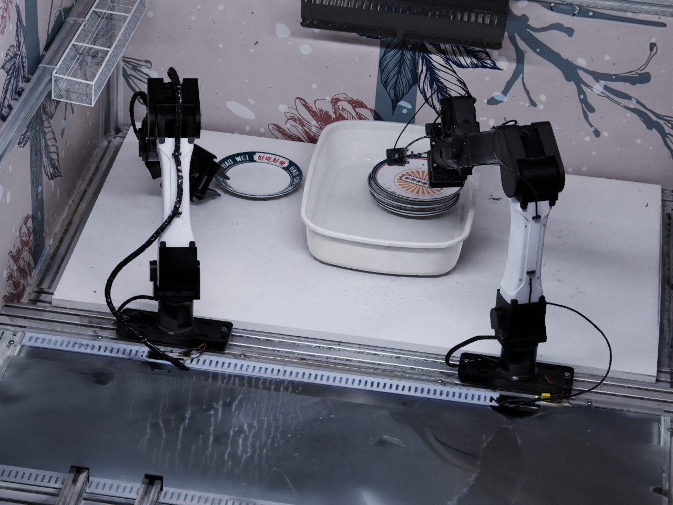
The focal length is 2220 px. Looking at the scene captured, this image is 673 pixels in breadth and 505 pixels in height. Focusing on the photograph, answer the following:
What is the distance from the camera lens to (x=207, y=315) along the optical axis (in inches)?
157.07

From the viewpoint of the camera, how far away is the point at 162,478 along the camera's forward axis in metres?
3.517

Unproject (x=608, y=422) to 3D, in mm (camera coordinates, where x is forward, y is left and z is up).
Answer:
(3784, -464, -290)

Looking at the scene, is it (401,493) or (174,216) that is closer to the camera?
(401,493)

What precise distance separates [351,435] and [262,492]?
0.724 ft

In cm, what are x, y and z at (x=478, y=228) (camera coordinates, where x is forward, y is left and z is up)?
(431.4, -27.5, 4.7)

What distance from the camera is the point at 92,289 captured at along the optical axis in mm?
4039

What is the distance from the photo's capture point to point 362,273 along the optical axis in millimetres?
4144

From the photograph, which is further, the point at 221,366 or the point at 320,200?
the point at 320,200

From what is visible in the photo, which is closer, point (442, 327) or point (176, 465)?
point (176, 465)

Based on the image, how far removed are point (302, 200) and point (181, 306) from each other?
432 millimetres

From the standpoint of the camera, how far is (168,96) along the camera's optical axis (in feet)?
12.933

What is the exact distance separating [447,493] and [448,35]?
3.426ft

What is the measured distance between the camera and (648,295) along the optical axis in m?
4.145

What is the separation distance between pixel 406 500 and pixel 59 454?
0.568 m

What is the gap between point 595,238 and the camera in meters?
4.311

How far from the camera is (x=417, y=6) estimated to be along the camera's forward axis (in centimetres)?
433.2
